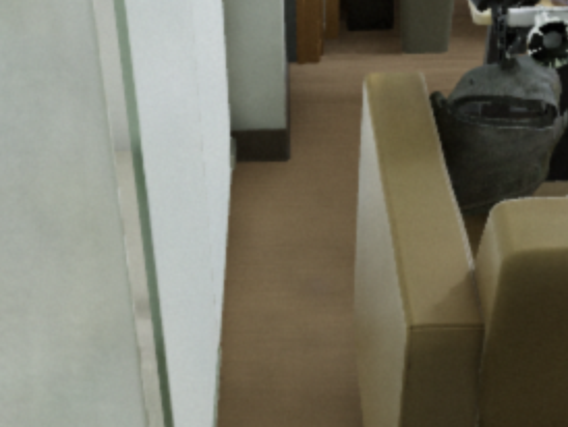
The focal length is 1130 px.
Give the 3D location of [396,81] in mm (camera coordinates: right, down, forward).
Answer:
(193, -225, 1941)

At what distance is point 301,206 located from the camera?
2881 millimetres

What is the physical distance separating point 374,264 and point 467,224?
0.236 meters

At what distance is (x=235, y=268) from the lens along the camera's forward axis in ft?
8.776

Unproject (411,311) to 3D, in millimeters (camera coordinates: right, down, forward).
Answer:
(161, 124, 1435)

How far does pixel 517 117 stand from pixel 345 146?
467 mm

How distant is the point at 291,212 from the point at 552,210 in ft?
5.085

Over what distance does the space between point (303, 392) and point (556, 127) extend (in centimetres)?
78.6

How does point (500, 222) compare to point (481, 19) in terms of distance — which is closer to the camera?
point (500, 222)

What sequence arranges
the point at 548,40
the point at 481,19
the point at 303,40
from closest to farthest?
the point at 548,40, the point at 481,19, the point at 303,40

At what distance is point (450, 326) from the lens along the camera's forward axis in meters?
1.415

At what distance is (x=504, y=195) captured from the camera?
6.402 feet

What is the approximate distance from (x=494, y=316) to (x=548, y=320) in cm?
6.3

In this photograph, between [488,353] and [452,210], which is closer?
[488,353]

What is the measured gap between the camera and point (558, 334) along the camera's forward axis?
54.11 inches

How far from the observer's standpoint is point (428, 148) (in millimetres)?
1754

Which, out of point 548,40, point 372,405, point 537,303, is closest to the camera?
point 548,40

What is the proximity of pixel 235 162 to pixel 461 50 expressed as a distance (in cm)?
100.1

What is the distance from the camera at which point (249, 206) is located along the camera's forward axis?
2.887m

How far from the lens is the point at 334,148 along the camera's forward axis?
10.192 ft

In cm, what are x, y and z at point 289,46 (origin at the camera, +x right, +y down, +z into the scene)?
(1.6, -51.7, 349.8)

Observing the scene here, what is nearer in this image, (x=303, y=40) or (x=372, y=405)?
(x=372, y=405)

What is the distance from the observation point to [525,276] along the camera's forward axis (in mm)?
1299
